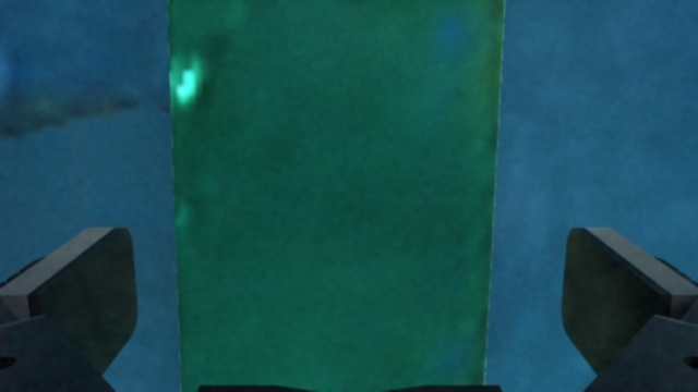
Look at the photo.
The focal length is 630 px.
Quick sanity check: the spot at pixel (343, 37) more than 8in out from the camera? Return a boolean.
false
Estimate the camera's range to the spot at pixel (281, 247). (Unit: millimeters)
144mm
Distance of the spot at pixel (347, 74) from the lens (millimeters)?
135mm
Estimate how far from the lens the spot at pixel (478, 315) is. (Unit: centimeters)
15cm
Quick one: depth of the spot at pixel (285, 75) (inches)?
5in
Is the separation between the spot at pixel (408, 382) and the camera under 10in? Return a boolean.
true
